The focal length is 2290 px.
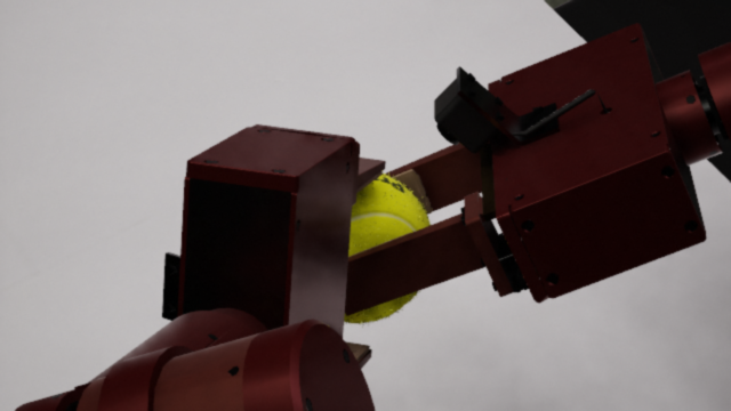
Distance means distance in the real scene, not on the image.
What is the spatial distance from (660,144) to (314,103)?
435 mm

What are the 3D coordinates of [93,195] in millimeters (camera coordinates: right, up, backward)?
(-151, 5, -1269)

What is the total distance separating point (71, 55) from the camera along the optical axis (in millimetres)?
1349

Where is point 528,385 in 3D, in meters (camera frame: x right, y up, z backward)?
(0.082, -0.091, -1.151)

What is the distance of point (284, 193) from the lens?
0.813 metres

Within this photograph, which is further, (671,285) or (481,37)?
(481,37)

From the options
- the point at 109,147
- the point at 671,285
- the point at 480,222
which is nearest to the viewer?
the point at 480,222

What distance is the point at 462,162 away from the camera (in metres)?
1.005

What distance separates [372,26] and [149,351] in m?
0.607

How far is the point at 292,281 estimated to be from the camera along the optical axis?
0.821 meters

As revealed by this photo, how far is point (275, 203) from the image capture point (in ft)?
2.672

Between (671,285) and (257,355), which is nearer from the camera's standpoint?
(257,355)

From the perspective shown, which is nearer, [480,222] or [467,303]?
[480,222]

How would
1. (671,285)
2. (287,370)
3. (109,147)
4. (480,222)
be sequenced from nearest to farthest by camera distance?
(287,370) < (480,222) < (671,285) < (109,147)

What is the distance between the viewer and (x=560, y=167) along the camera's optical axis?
91.7 cm

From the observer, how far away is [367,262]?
3.111 feet

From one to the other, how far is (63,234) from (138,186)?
0.169 ft

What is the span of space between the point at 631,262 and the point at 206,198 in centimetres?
18.6

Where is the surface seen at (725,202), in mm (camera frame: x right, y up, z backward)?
(193, 2, -1223)

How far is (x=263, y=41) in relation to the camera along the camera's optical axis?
134.3 cm

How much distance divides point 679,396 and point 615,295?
2.90 inches

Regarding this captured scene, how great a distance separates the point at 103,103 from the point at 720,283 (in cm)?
37.4

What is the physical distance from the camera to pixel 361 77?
51.77 inches
